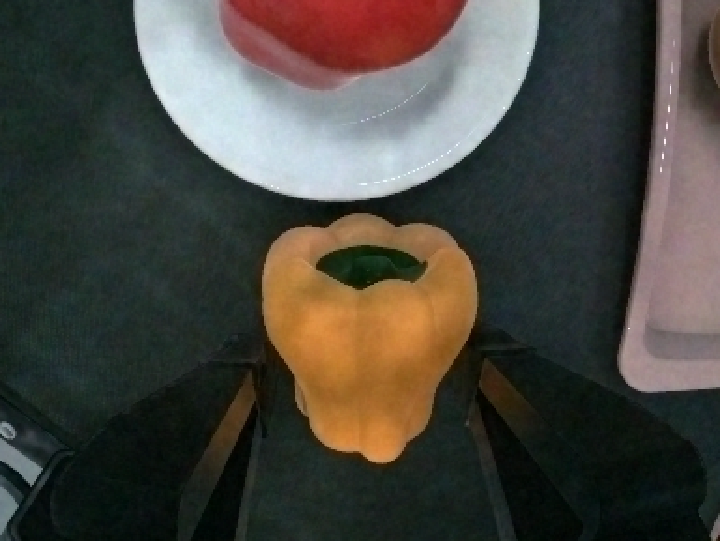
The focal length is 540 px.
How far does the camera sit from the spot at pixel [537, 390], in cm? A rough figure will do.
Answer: ~9 centimeters
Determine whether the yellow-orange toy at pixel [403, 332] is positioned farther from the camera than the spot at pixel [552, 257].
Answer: no
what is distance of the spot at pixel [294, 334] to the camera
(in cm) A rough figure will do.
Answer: ~10 centimeters
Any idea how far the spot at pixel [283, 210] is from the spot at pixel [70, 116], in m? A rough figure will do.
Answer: ~0.07 meters
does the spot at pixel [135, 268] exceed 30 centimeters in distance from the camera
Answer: no
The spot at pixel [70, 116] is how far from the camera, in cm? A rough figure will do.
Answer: ~13 centimeters
